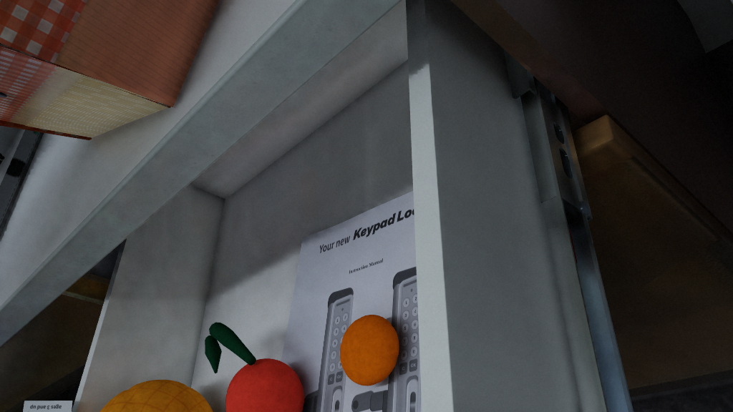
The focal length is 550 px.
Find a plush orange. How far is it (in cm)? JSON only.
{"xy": [361, 360], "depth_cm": 30.8}
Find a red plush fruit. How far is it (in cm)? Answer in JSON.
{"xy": [260, 377], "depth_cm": 34.8}
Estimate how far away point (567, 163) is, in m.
0.297
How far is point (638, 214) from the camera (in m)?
0.376
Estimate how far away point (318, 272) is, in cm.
41.5
